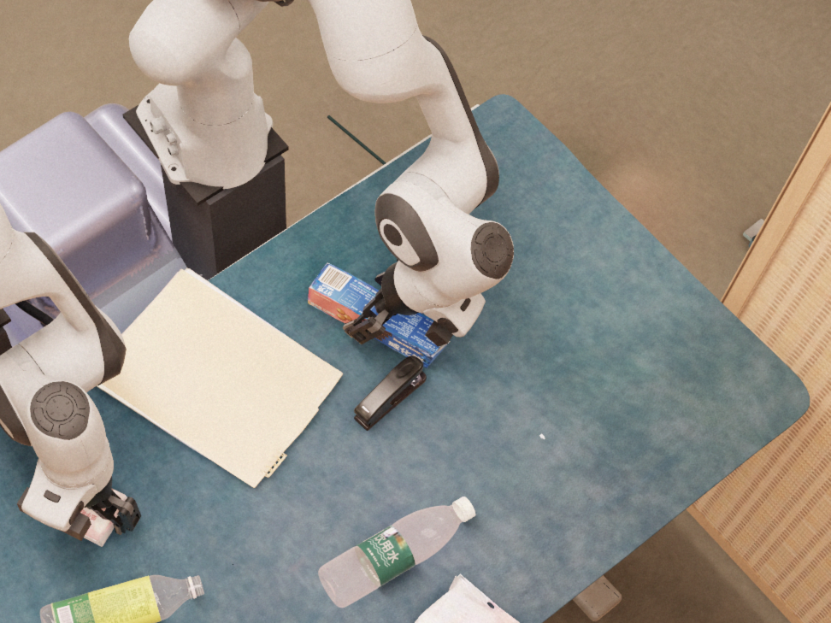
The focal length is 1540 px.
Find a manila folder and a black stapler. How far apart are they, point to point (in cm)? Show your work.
Manila folder: pixel (211, 386), depth ≈ 218.2 cm
Black stapler: pixel (367, 414), depth ≈ 212.6 cm
Offset across the image ≈ 22.0 cm
Depth offset = 218.2 − 212.6 = 5.6 cm
Total distance = √(offset across the image² + depth offset²) = √(22.0² + 5.6²) = 22.7 cm
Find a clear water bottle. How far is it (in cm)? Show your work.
Location: (413, 531)
Edges: (325, 591), (460, 511)
Apparent size = √((460 − 325)² + (591 − 511)²) = 157 px
Real size ≈ 20.9 cm
Distance from the camera = focal length × real size ÷ apparent size = 1540 × 20.9 ÷ 157 = 205.0 cm
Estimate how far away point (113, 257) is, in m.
2.382
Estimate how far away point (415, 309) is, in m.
2.038
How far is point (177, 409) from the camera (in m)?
2.167
